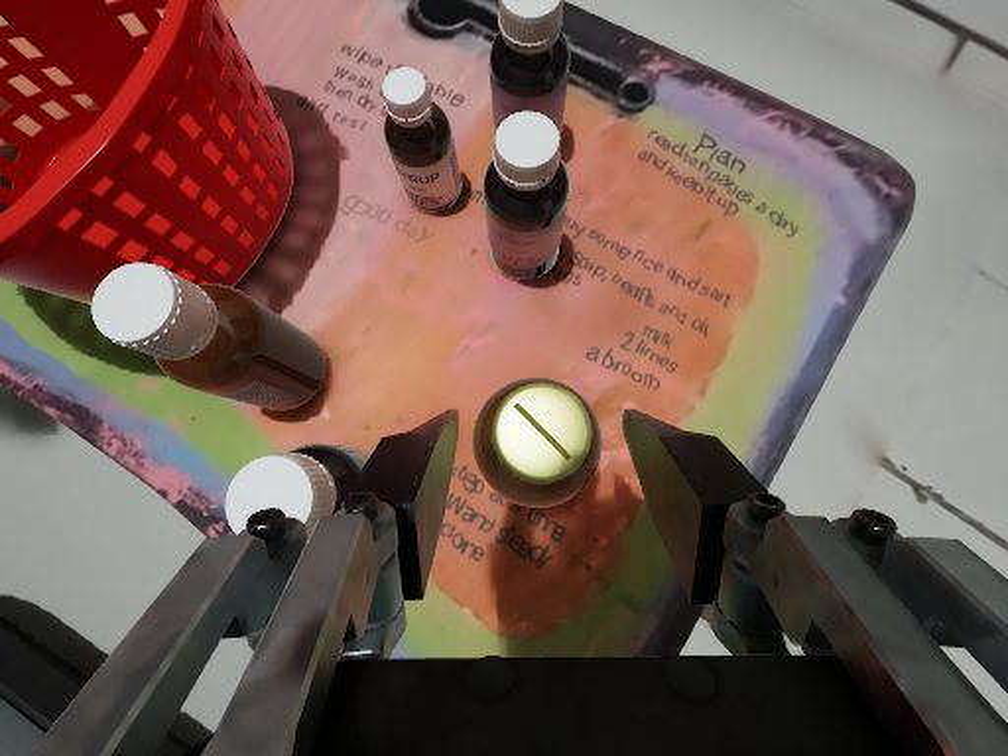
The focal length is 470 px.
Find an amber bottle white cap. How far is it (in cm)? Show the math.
Pixel: (249, 369)
Edge pixels: (221, 397), (273, 313)
Apparent span = sqrt((273 - 221)**2 + (397 - 313)**2) = 99 px
True span ~ 4.6 cm
Distance = focal length * true span / apparent span = 470 * 4.6 / 99 = 21.8 cm
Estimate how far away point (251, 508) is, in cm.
16.3
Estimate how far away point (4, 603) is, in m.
0.505
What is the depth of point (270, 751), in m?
0.034
